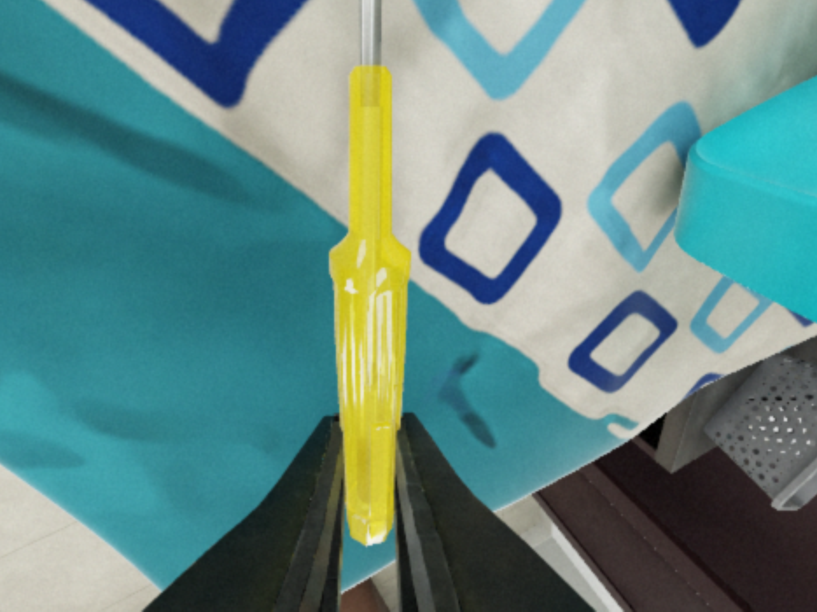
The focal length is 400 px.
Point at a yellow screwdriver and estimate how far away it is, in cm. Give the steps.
Pixel: (373, 275)
Edge pixels: (329, 264), (410, 264)
Apparent span = 410 - 329 = 81 px
True span ≈ 1.3 cm
Distance from the camera = focal length * true span / apparent span = 400 * 1.3 / 81 = 6.4 cm
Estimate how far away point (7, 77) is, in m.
0.072
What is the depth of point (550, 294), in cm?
13.9
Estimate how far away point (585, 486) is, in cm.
91.2
